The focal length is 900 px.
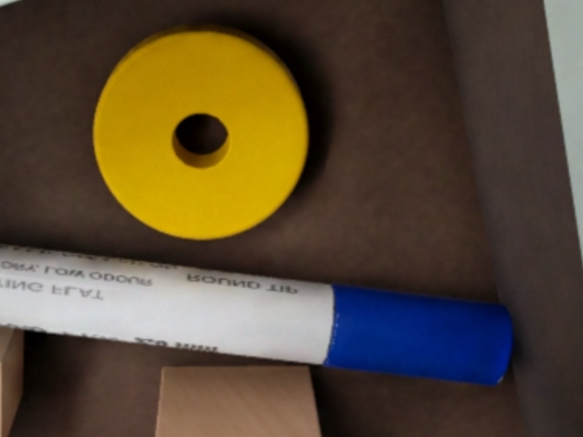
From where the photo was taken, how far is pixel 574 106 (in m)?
0.100

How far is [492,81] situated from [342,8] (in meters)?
0.032

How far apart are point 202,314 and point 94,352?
0.101ft

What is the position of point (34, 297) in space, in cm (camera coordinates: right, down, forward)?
(-4.5, 1.4, 15.3)

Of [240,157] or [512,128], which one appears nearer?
[512,128]

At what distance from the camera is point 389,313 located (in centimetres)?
16.2

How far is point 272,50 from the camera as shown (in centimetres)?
15.5

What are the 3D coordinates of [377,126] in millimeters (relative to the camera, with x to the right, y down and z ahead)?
(15, -16, 162)

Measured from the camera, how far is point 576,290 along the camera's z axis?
0.120 metres

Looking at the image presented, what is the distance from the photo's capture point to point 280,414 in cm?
16.3

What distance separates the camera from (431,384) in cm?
18.3

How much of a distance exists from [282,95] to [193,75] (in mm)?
15

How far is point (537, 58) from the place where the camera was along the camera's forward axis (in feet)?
0.358

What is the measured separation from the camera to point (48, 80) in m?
0.154

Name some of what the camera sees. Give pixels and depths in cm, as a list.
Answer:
- yellow disc [145, 131]: 15.1 cm
